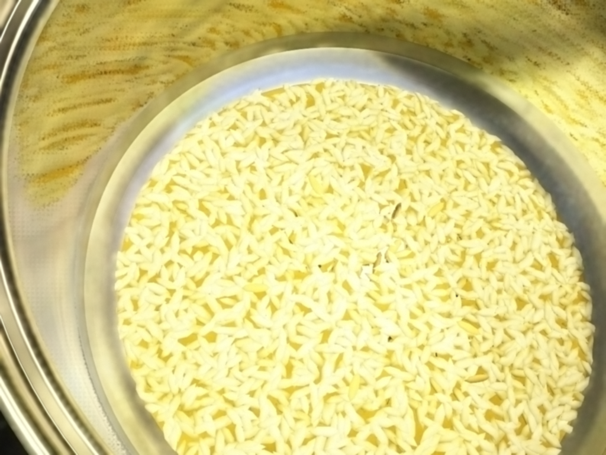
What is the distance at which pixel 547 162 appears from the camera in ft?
0.708

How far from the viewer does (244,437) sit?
16.9 cm

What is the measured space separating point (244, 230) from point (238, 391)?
46 mm

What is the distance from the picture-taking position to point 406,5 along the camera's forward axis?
20.2 centimetres

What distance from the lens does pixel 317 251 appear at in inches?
7.63

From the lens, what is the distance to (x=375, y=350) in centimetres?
18.4

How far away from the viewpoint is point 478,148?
0.220 metres

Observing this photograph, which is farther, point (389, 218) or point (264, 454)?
point (389, 218)

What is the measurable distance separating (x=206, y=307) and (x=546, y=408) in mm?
99

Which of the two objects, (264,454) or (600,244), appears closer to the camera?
(264,454)

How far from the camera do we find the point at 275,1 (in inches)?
7.57

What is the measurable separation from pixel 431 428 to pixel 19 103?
5.01 inches

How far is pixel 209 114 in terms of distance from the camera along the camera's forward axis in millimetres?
208

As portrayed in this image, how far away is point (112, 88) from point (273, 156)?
56 millimetres

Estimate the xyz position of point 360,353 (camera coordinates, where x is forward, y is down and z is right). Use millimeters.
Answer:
(183, 35, 16)

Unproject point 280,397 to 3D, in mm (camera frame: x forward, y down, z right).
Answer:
(175, 45, -6)

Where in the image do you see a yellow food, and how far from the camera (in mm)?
(412, 272), 197 mm

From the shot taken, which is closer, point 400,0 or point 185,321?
point 185,321
